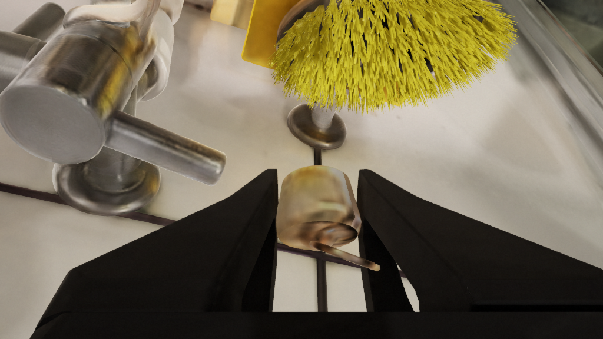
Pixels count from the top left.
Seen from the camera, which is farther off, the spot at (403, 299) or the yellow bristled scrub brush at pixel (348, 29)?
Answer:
the yellow bristled scrub brush at pixel (348, 29)
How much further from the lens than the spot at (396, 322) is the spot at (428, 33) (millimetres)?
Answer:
205 millimeters
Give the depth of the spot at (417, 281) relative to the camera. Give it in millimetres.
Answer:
73 millimeters
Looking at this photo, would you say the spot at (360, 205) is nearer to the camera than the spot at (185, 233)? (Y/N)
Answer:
N
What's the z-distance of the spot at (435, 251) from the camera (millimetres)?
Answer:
65 millimeters
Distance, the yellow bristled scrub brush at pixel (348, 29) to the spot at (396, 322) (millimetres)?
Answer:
221 millimeters
